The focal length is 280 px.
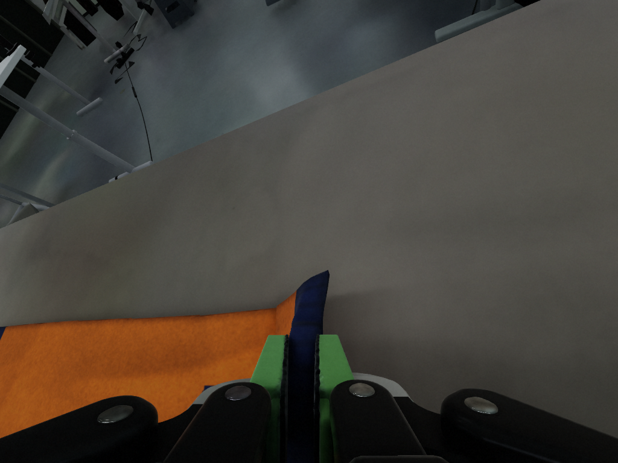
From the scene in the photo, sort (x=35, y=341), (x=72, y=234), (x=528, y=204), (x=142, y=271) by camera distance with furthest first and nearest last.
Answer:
(x=72, y=234), (x=35, y=341), (x=142, y=271), (x=528, y=204)

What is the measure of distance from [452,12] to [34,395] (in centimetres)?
191.0

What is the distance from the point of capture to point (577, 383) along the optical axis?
0.112 meters

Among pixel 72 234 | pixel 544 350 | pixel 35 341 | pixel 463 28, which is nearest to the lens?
pixel 544 350

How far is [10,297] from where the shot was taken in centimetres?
34.8

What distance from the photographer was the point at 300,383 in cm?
7.9

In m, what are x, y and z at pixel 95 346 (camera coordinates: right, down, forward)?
(-0.178, 0.096, 0.236)

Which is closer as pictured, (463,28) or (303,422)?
(303,422)

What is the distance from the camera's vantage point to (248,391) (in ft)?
0.169

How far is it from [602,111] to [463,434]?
189mm

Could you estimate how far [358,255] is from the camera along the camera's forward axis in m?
0.173

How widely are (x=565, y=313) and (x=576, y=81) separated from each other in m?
0.129

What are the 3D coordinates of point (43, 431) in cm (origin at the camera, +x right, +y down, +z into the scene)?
(-3.8, 2.9, 4.1)

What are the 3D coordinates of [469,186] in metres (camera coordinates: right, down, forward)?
(0.090, -0.025, 0.160)

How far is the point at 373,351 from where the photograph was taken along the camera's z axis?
14.8cm

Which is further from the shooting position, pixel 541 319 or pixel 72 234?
pixel 72 234

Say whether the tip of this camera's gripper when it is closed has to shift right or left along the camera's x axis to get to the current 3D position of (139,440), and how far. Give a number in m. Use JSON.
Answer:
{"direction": "left", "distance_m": 0.024}

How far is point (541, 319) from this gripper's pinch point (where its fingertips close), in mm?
107

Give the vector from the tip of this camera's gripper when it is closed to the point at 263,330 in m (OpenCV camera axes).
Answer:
(-0.027, 0.013, 0.079)

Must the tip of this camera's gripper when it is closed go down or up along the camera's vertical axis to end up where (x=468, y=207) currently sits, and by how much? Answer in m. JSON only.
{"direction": "up", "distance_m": 0.061}

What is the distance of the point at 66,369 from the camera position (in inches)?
9.47

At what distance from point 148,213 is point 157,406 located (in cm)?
18.0

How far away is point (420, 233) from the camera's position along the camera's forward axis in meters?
0.162

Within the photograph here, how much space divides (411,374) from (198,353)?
134 mm

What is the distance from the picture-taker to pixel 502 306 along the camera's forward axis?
13.2 cm

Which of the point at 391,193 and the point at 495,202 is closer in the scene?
the point at 495,202

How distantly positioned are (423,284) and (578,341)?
0.206 ft
